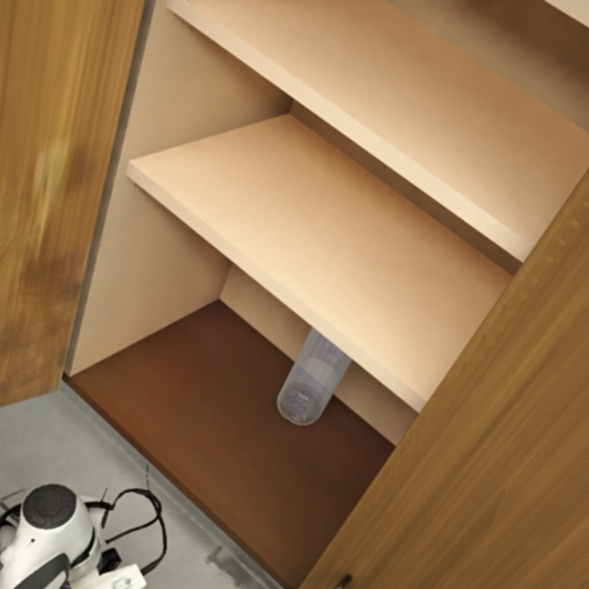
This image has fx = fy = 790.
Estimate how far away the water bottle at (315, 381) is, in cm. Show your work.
True size ≈ 7.1 cm
Opposite edges: (291, 368), (333, 392)
Size in pixels = √((333 − 291)² + (392 − 368)²) = 48 px
Depth = focal length × true size ÷ size in pixels = 790 × 7.1 ÷ 48 = 116.9 cm
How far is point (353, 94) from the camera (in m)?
0.75
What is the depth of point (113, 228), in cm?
96.6
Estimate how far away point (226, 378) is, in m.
1.23
